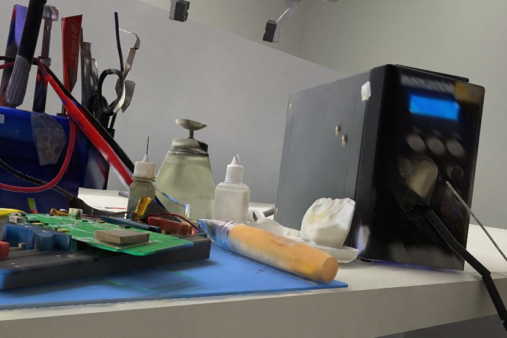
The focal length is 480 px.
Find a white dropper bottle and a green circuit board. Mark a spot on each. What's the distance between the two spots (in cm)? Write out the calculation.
White dropper bottle: at (226, 204), depth ≈ 45.1 cm
Green circuit board: at (106, 234), depth ≈ 23.9 cm
Offset in the image plane ≈ 7.4 cm
Depth offset = 45.1 - 23.9 = 21.2 cm
Straight-line distance = √(offset in the image plane² + depth offset²) = √(7.4² + 21.2²) = 22.5 cm
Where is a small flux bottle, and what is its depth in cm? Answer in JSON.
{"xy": [136, 191], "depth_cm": 39.6}
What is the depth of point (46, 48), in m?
0.420
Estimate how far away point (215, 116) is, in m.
1.205
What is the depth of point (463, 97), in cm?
42.8
